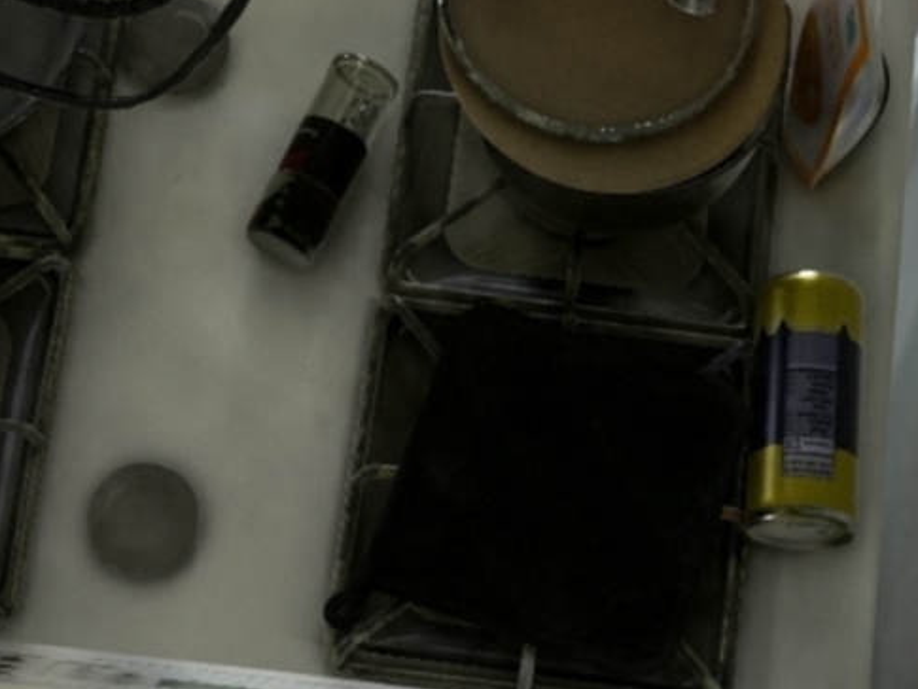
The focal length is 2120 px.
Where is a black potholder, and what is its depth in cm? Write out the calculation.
Pixel: (564, 519)
Opposite edges: (401, 461), (703, 564)
Size in the image = √((703 - 401)² + (564 - 461)²) = 319 px
Physical size ≈ 16.9 cm
Depth = focal length · physical size / size in the image = 2120 · 16.9 / 319 = 112.3 cm
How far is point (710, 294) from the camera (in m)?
1.218
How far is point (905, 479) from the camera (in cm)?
141.2
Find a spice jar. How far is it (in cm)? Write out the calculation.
Pixel: (326, 175)
Opposite edges: (272, 257), (373, 60)
Size in the image = √((373 - 272)² + (257 - 60)²) = 221 px
Physical size ≈ 12.5 cm
Depth = focal length · physical size / size in the image = 2120 · 12.5 / 221 = 119.9 cm
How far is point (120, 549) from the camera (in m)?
1.147
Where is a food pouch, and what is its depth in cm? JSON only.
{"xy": [822, 78], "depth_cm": 113.4}
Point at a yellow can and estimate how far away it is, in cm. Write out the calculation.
Pixel: (788, 411)
Opposite edges: (800, 548), (809, 270)
Size in the image = √((809 - 800)² + (548 - 270)²) = 278 px
Physical size ≈ 15.1 cm
Depth = focal length · physical size / size in the image = 2120 · 15.1 / 278 = 115.2 cm
